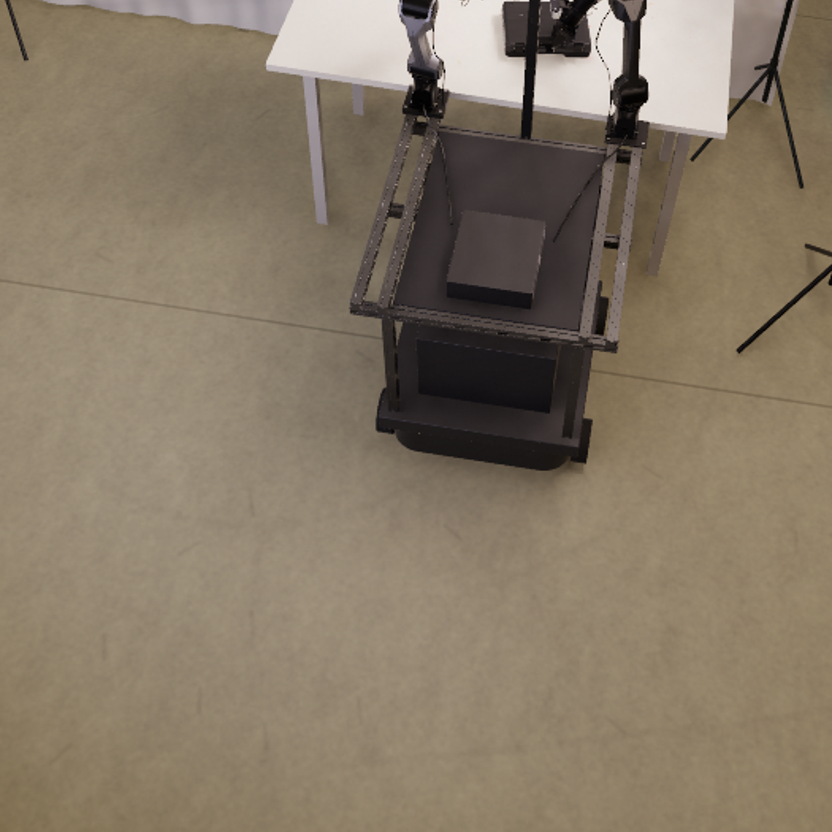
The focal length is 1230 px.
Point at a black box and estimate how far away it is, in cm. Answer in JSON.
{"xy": [509, 252], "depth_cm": 331.1}
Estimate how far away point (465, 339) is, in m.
3.47
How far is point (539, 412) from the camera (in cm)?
366.7
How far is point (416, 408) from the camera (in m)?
3.66
